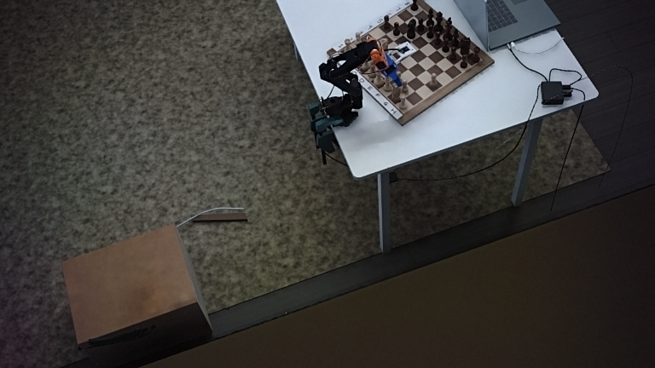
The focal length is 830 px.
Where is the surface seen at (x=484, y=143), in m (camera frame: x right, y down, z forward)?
(0.632, -0.163, 3.311)

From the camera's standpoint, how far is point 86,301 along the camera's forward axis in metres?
2.775

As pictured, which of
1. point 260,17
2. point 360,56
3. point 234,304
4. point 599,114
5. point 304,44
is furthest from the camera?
point 260,17

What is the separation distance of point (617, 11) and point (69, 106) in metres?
2.426

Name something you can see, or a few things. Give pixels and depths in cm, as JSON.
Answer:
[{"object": "usb hub", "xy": [557, 86], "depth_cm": 250.9}]

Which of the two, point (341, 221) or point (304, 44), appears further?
point (341, 221)

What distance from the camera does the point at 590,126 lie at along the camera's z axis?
10.915 ft

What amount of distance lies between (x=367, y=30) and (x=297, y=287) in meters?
0.985

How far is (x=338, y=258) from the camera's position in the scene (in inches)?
121.75

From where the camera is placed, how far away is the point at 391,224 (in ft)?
10.338

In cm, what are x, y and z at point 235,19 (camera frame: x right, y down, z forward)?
(-41.8, -75.2, 375.7)

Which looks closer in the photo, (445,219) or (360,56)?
(360,56)

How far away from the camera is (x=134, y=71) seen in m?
3.640

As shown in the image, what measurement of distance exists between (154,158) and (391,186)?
3.215 ft

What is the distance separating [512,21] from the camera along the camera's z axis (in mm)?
2669

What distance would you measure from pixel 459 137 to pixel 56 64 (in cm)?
205.8

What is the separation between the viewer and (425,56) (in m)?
2.624

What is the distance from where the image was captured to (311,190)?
3256 mm
